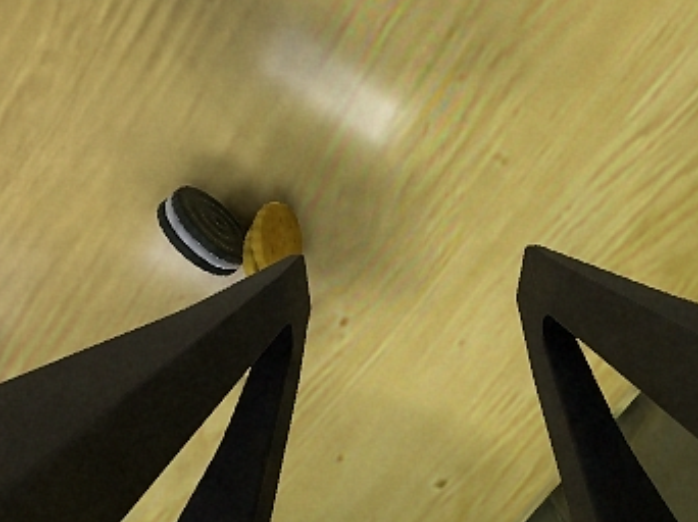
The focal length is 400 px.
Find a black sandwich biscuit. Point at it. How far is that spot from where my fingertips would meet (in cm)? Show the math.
Where the fingertips would meet: pixel (413, 277), depth ≈ 8.5 cm
Black sandwich biscuit: pixel (215, 241), depth ≈ 15.1 cm
Ahead = object depth - fingertip depth = 15.1 - 8.5 = 6.6 cm
Right of the fingertips ≈ -7.2 cm
Down from the fingertips ≈ -0.4 cm
Total distance = sqrt(ahead^2 + right^2 + down^2) = sqrt(6.6^2 + (-7.2)^2 + (-0.4)^2) = 9.8 cm
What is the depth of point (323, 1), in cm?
16.8
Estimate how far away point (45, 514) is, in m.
0.025
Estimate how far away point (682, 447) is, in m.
0.230
